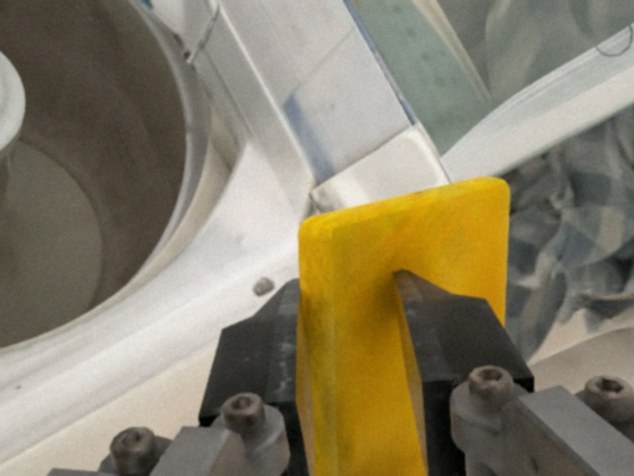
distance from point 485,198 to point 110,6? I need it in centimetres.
Looks like 51.6 centimetres.

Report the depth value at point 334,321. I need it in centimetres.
The camera is 12.2 centimetres from point 334,321.

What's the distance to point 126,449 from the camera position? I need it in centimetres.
Approximately 6.8 centimetres.

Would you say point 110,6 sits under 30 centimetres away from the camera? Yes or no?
no

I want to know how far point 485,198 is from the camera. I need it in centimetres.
Depth: 15.8 centimetres.

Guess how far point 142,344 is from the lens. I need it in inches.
Looks like 10.4 inches.

